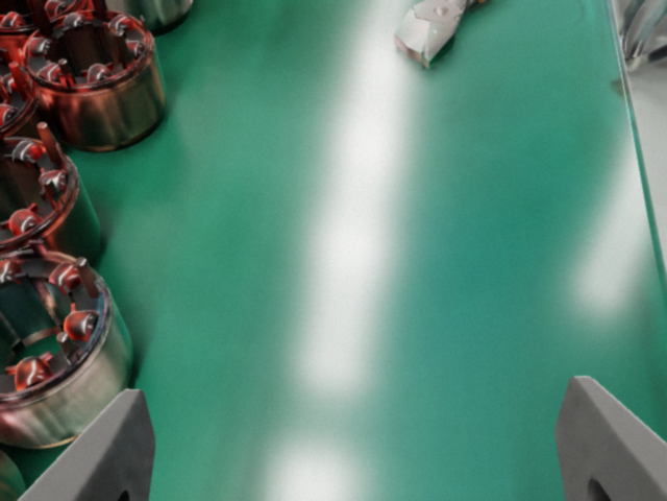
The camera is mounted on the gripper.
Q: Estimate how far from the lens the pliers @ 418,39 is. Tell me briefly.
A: Relative to the camera, the pliers @ 418,39 sits at a depth of 30.0 centimeters.
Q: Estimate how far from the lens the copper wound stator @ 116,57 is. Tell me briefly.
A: Relative to the camera, the copper wound stator @ 116,57 sits at a depth of 27.8 centimeters.
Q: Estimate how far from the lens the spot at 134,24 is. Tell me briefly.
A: Relative to the camera, the spot at 134,24 sits at a depth of 26.9 centimeters.
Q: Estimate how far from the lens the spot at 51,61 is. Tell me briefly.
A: Relative to the camera, the spot at 51,61 sits at a depth of 26.0 centimeters.
